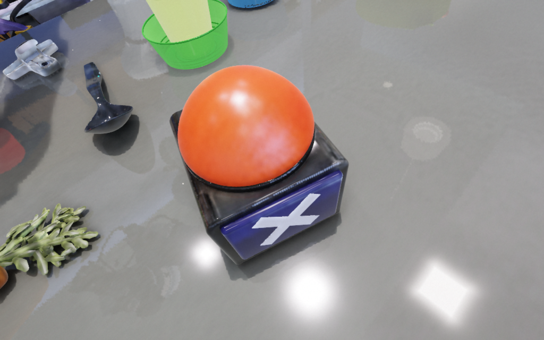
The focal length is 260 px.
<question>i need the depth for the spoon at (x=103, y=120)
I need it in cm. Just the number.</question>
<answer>31.5</answer>
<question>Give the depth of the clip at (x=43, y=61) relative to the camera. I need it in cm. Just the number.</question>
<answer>40.8</answer>
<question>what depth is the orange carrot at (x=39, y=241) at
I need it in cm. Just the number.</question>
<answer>22.1</answer>
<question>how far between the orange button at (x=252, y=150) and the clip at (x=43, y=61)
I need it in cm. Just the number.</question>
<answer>46.9</answer>
